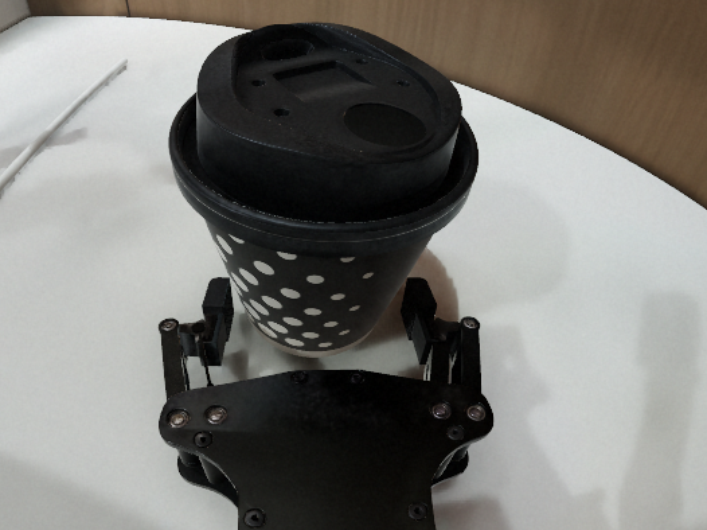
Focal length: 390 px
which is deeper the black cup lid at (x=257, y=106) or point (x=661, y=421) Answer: Point (x=661, y=421) is further away.
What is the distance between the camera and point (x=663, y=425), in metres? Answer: Close to 0.152 metres.
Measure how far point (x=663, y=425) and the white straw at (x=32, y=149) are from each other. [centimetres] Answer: 44.2 centimetres or so.
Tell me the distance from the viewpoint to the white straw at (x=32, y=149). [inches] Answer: About 8.5 inches.
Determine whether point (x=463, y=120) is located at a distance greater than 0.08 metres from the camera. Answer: Yep.
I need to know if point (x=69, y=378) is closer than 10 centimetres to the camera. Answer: Nope.
